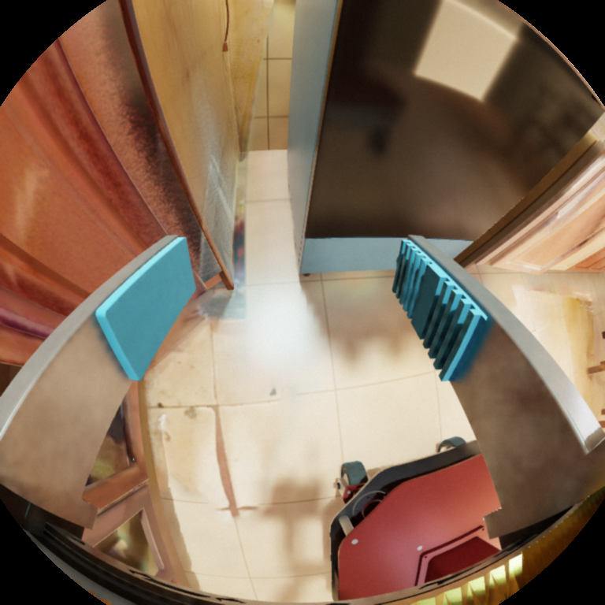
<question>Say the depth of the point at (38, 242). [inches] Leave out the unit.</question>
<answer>6.6</answer>
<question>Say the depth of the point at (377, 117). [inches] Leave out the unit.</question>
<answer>10.2</answer>
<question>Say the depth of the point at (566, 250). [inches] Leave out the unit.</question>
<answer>20.6</answer>
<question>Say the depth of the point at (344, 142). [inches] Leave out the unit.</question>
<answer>12.0</answer>
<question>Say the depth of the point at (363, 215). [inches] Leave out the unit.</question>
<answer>19.1</answer>
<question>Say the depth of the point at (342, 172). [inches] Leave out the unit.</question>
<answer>14.3</answer>
